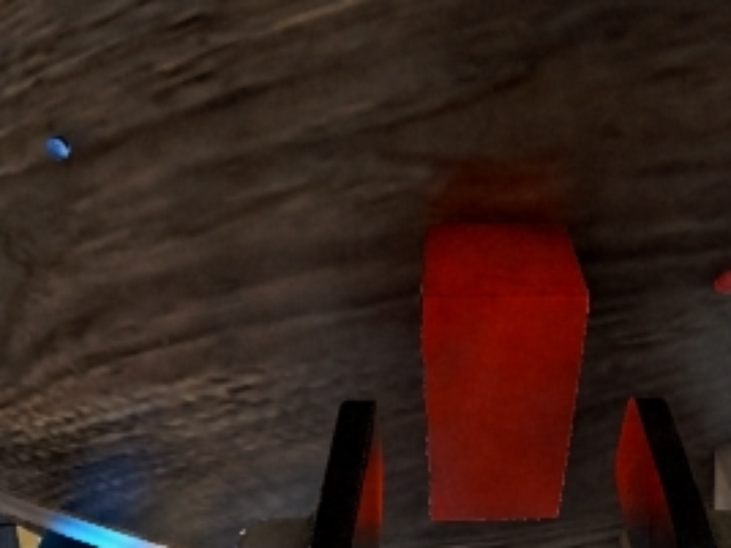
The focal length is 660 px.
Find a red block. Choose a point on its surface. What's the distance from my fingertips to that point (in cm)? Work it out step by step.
Where the fingertips would meet: at (502, 429), depth ~ 12.7 cm
Red block: at (522, 317), depth ~ 11.4 cm
Ahead = object depth - fingertip depth = 11.4 - 12.7 = -1.3 cm
Right of the fingertips ~ 0.2 cm
Down from the fingertips ~ -2.2 cm
Distance = sqrt(ahead**2 + right**2 + down**2) = sqrt((-1.3)**2 + 0.2**2 + (-2.2)**2) = 2.6 cm
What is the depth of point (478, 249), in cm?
12.6
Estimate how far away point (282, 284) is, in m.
0.14
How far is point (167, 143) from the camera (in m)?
0.13
